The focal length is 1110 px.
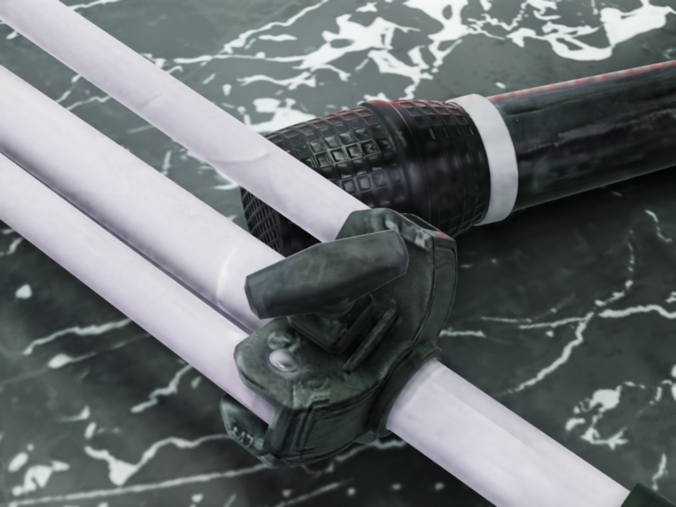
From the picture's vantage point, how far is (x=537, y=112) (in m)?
0.314

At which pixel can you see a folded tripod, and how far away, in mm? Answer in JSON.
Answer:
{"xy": [177, 262], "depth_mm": 268}

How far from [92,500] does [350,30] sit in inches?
7.83

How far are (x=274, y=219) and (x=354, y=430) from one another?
0.068m

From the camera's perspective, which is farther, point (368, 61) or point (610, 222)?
point (368, 61)

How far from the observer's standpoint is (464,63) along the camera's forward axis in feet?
1.269

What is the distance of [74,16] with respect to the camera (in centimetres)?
28.9

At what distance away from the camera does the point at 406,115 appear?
0.301 m

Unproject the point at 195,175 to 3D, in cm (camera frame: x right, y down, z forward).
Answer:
(-4.5, -2.4, 34.7)

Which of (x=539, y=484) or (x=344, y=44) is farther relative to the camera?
(x=344, y=44)

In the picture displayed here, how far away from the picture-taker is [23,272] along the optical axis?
32.0 centimetres

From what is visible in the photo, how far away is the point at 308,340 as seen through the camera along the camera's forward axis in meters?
0.244

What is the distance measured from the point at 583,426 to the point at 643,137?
89 millimetres

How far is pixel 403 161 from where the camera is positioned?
29.3cm

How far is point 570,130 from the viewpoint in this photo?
31.4 centimetres

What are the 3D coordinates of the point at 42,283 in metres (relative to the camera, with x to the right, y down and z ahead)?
(-0.084, 0.009, 0.317)

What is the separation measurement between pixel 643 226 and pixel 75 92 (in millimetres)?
190

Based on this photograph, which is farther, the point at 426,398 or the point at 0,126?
the point at 0,126
